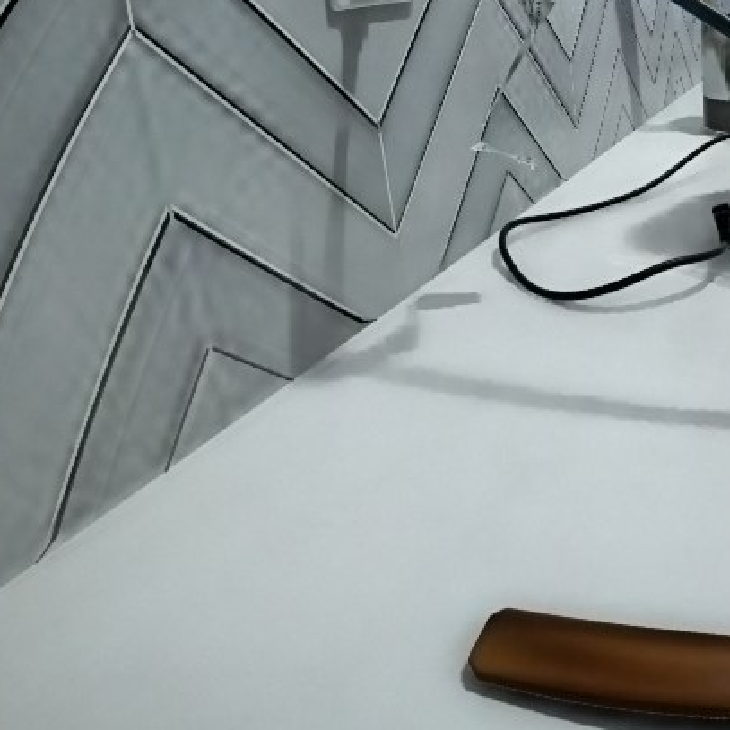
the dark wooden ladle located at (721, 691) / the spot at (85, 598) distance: 22 cm
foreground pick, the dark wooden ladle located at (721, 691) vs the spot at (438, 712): the dark wooden ladle located at (721, 691)
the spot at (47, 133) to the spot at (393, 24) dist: 23 cm
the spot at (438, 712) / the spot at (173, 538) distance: 13 cm
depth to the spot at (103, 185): 25 cm
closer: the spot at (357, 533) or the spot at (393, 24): the spot at (357, 533)
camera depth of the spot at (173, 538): 26 cm
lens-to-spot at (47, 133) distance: 22 cm
